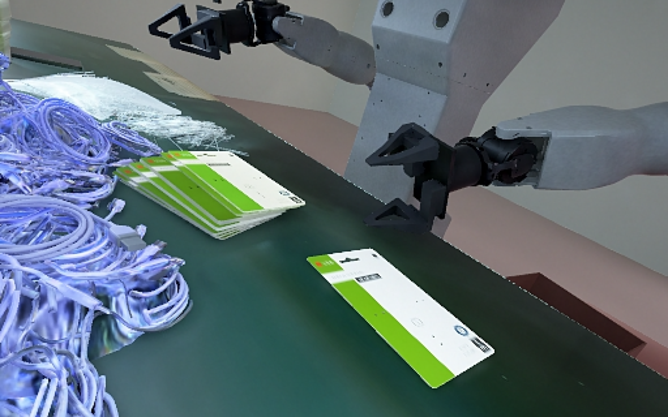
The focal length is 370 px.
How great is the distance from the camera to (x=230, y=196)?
0.444 metres

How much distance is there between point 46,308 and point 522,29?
860 millimetres

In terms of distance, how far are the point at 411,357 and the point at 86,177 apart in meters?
0.363

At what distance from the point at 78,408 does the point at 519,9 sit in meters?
0.843

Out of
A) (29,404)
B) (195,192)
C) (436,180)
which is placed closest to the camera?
(29,404)

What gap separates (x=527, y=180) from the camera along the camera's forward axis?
1.749 feet

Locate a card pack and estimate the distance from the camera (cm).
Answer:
(188, 215), 40.1 cm

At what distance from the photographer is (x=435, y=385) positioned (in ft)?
0.952

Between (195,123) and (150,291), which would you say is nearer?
(150,291)

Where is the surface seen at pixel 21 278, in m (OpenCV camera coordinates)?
(-0.167, 0.037, 0.198)

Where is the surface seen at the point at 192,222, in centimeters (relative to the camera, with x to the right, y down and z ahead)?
(-15.2, 1.5, 39.7)

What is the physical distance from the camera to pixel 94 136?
1.517 feet

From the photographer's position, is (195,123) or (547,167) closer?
(547,167)

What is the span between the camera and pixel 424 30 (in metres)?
0.631

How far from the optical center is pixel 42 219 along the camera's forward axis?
0.276m

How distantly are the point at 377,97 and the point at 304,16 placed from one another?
0.216 m

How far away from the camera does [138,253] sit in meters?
0.276

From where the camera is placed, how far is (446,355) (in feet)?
1.073
